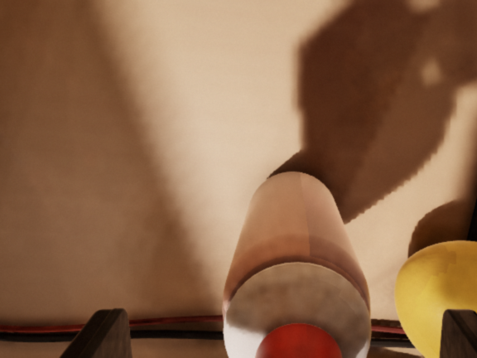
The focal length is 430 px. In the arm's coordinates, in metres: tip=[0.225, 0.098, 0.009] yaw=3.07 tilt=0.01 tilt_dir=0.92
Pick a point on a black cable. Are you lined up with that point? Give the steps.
Black cable: pixel (41, 339)
Going straight down, the gripper lands at: (286, 212)
Gap right in the picture ≈ -0.122 m
Gap up in the picture ≈ -0.065 m
Picture right, in the arm's axes = (cos(yaw), sin(yaw)) = (cos(3.07), sin(3.07)) = (-0.997, 0.072)
Picture up, in the arm's axes = (-sin(yaw), cos(yaw)) = (-0.072, -0.997)
Move = gap right · picture right + gap up · picture up = -0.122 · (-0.997, 0.072) + (-0.065) · (-0.072, -0.997) = (0.126, 0.056) m
New position = tip + move = (0.225, 0.098) + (0.126, 0.056) = (0.351, 0.154) m
Distance to move = √(0.126² + 0.056²) = 0.138 m
Lined up (within 0.02 m)? 0.138 ≥ 0.02, so no
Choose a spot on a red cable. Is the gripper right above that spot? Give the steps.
Red cable: pixel (43, 329)
Going straight down, the gripper lands at: (286, 212)
Gap right in the picture ≈ -0.121 m
Gap up in the picture ≈ -0.060 m
Picture right, in the arm's axes = (cos(yaw), sin(yaw)) = (cos(3.07), sin(3.07)) = (-0.997, 0.072)
Picture up, in the arm's axes = (-sin(yaw), cos(yaw)) = (-0.072, -0.997)
Move = gap right · picture right + gap up · picture up = -0.121 · (-0.997, 0.072) + (-0.060) · (-0.072, -0.997) = (0.125, 0.051) m
New position = tip + move = (0.225, 0.098) + (0.125, 0.051) = (0.350, 0.149) m
Distance to move = √(0.125² + 0.051²) = 0.135 m
Lined up (within 0.02 m)? 0.135 ≥ 0.02, so no
